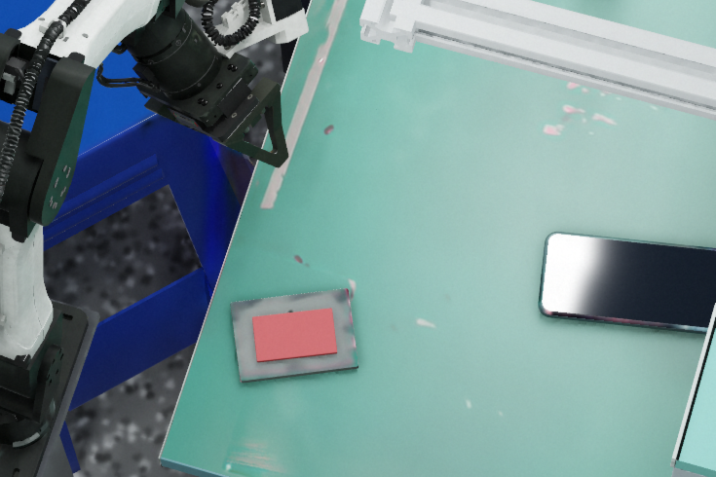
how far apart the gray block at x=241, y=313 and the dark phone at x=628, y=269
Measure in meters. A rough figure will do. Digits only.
0.3
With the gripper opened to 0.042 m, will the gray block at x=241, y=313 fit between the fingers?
Nope.
